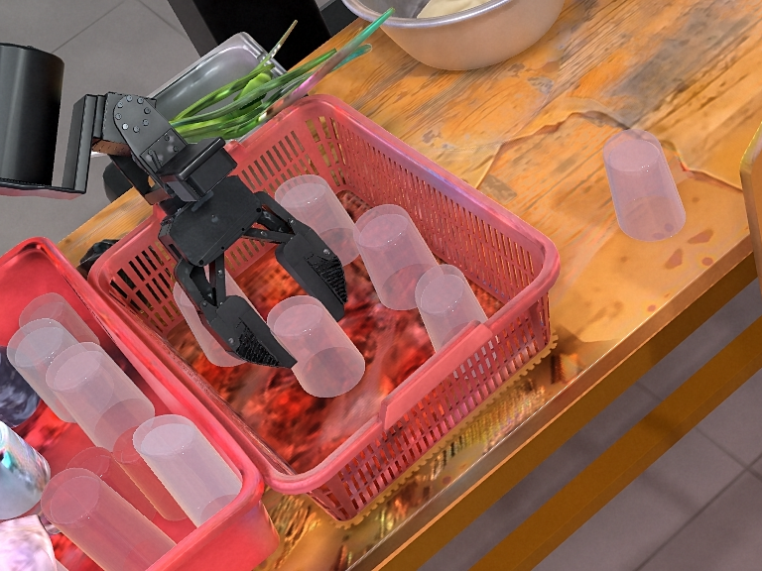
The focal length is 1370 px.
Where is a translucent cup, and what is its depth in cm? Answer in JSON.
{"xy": [324, 340], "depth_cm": 119.5}
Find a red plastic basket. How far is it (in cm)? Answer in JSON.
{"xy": [390, 396], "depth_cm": 106.8}
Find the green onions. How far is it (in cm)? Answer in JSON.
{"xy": [305, 83], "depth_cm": 133.9}
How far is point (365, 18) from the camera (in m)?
1.42
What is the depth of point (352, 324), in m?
1.29
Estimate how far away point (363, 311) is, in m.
1.30
